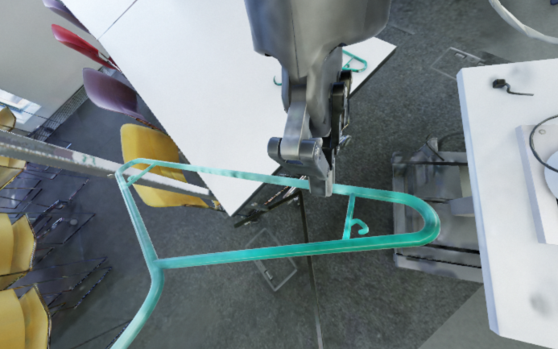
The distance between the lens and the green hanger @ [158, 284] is fourteen centimetres.
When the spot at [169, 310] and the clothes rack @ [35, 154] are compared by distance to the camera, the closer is the clothes rack @ [35, 154].
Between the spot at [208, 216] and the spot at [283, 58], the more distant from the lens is the spot at [208, 216].
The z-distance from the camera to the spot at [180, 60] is eighty-six centimetres.
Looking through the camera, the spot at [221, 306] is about one hundred twenty-four centimetres away.
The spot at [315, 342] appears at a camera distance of one hundred four centimetres.
